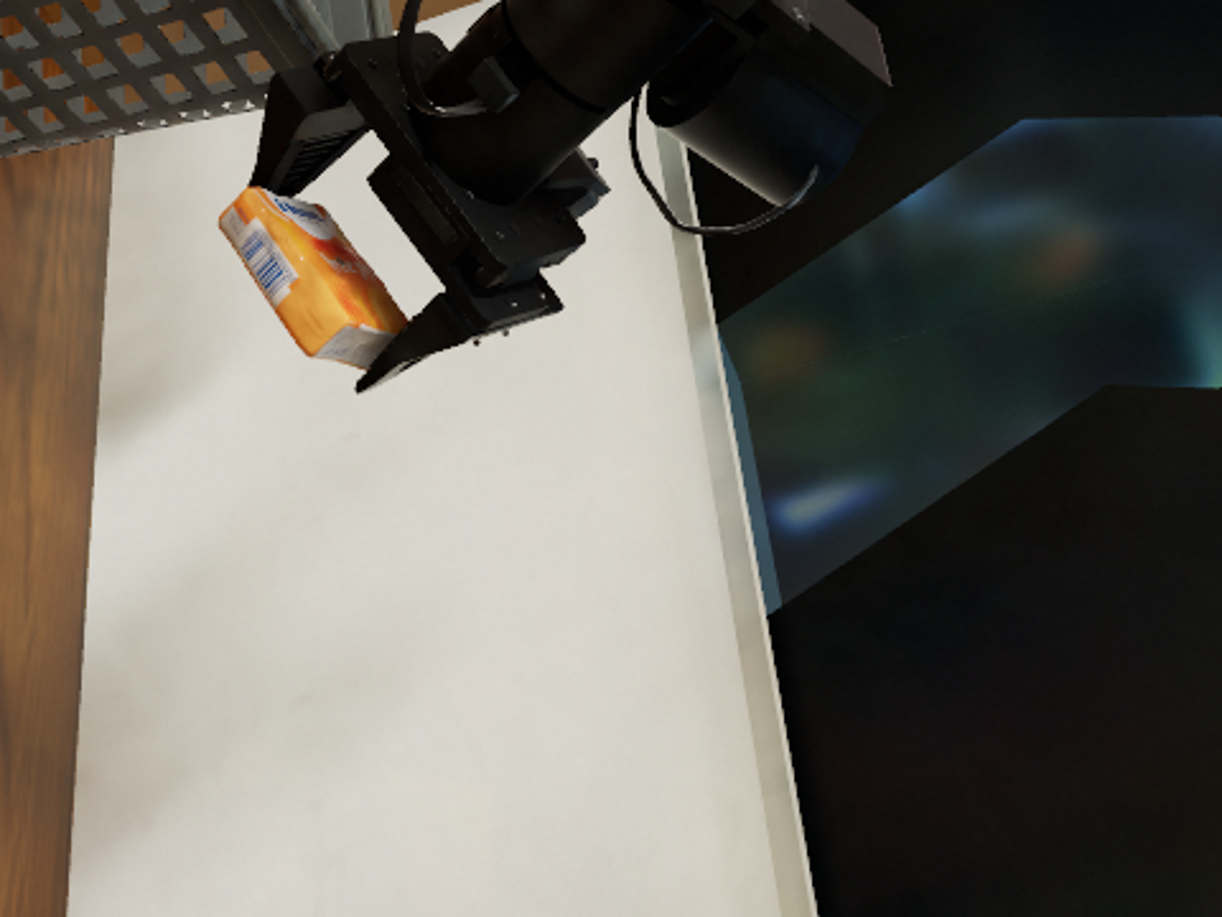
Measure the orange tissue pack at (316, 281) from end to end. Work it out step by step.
True span ≈ 8.0 cm
Edges: (246, 188), (374, 359)
Apparent span = √((374 − 246)² + (359 − 188)²) = 214 px
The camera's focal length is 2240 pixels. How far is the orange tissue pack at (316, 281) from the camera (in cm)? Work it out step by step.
Depth = focal length × true span ÷ apparent span = 2240 × 8.0 ÷ 214 = 83.7 cm
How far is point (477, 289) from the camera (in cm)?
80.1
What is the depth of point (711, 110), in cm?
77.3
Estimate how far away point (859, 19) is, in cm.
79.4
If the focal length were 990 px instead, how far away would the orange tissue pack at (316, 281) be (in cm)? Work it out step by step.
Depth = focal length × true span ÷ apparent span = 990 × 8.0 ÷ 214 = 37.0 cm
